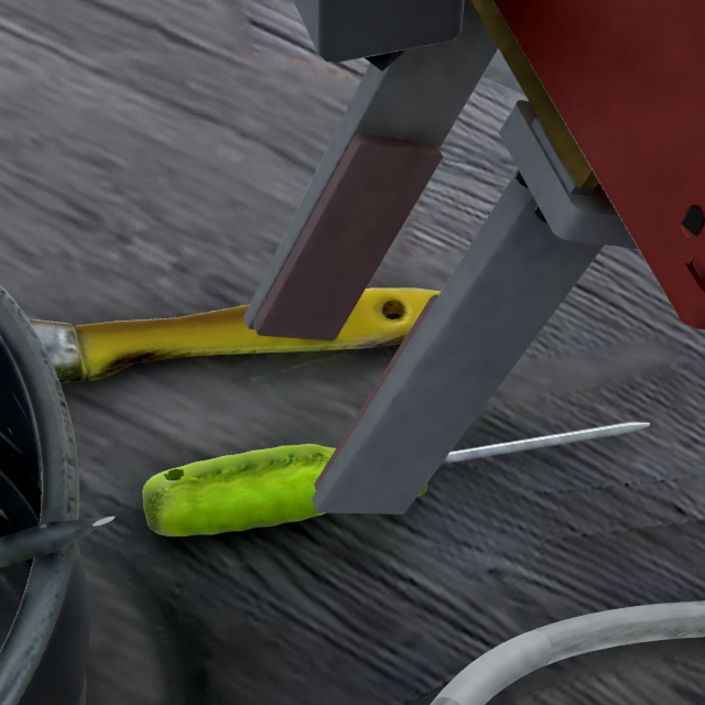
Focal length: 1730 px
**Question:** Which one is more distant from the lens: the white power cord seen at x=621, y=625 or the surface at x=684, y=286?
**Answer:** The white power cord seen at x=621, y=625

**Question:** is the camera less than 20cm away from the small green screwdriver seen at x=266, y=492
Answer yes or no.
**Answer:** No

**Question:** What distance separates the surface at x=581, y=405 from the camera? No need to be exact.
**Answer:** Approx. 50cm

